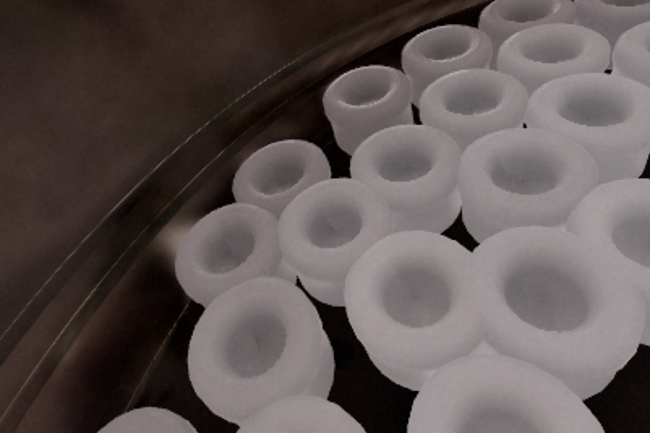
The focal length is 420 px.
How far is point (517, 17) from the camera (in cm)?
12.3
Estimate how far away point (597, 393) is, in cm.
6.4
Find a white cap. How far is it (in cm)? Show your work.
Location: (243, 257)
Edge pixels: (175, 267), (278, 240)
Size in the image = sqrt((278 - 175)**2 + (267 - 240)**2) = 106 px
Physical size ~ 2.3 cm
Distance = focal length * physical size / size in the image = 420 * 2.3 / 106 = 9.1 cm
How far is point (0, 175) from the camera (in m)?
0.071
